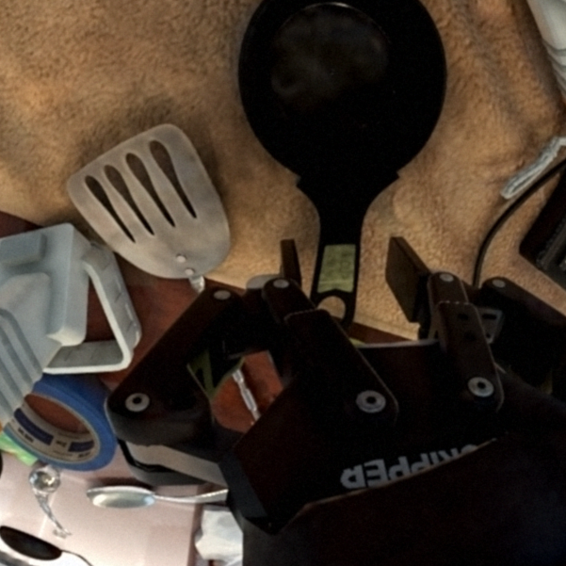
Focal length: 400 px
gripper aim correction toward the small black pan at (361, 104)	0.011 m to the right / 0.063 m up
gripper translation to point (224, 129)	0.053 m to the left / 0.050 m up / 0.034 m forward
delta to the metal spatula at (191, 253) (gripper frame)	0.071 m to the left / 0.013 m down / 0.028 m forward
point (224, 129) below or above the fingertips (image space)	above
